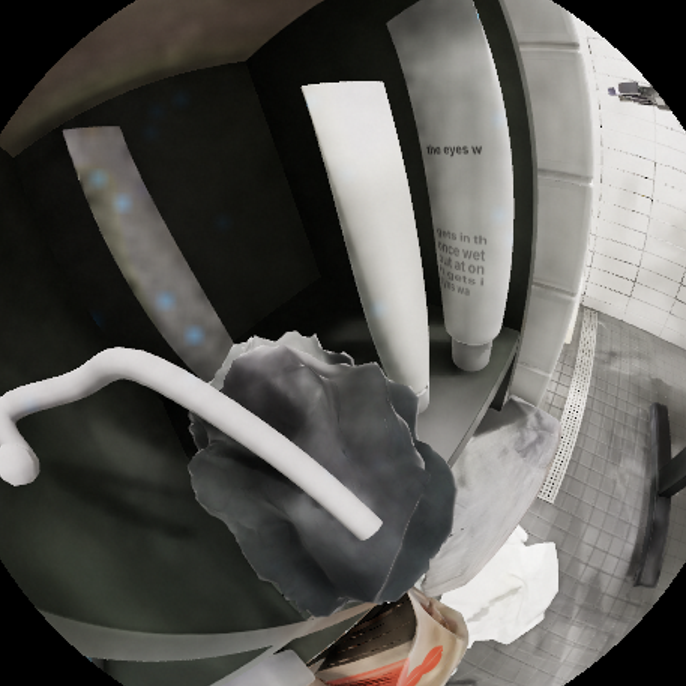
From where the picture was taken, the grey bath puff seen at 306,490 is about 0.039 meters away.
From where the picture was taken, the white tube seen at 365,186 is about 0.067 meters away.
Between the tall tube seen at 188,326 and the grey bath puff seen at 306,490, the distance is 0.114 meters.
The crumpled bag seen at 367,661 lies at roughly 0.167 meters from the camera.
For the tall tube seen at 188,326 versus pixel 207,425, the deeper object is the tall tube seen at 188,326.
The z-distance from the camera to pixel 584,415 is 0.629 meters.
